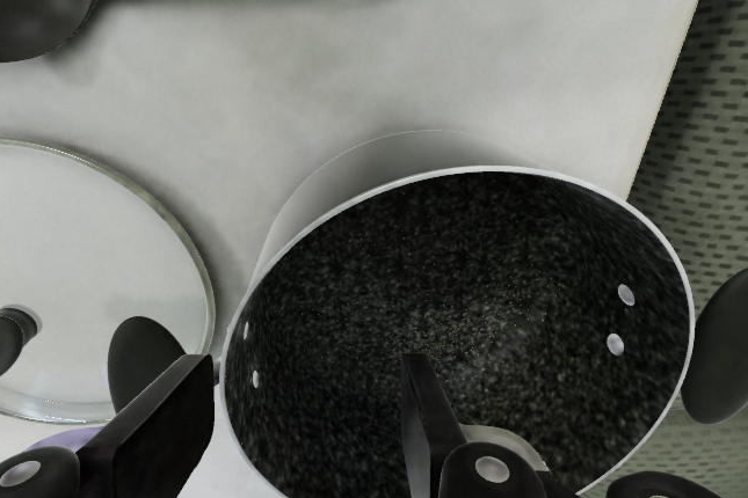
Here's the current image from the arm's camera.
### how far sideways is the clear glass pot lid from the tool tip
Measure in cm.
Left by 18 cm

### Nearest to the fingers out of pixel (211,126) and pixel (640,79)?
Pixel (211,126)

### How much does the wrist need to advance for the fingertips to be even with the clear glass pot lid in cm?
Roughly 13 cm

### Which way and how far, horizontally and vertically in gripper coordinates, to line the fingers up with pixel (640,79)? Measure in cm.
Right by 20 cm, up by 13 cm

